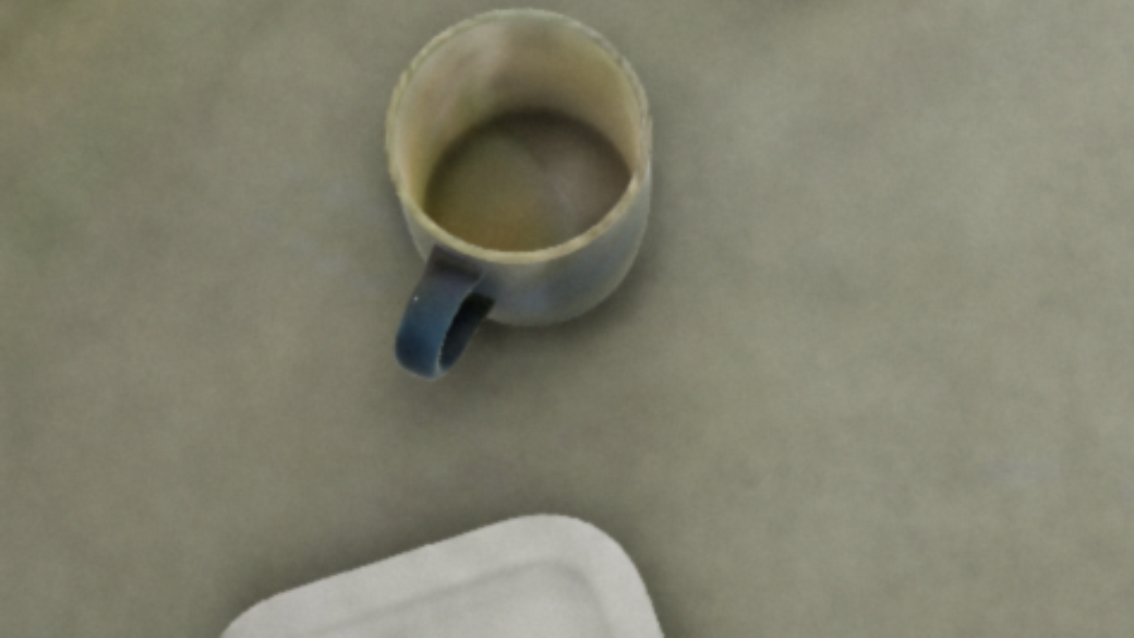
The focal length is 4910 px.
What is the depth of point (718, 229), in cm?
119.0
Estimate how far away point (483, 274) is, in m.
1.127
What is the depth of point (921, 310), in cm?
118.3
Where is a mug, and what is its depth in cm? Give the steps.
Pixel: (495, 157)
Opposite edges: (400, 198), (651, 186)
Apparent size = sqrt((651 - 400)**2 + (198 - 186)**2) = 251 px
Real size ~ 5.9 cm
Distance from the camera = focal length * real size / apparent size = 4910 * 5.9 / 251 = 115.4 cm
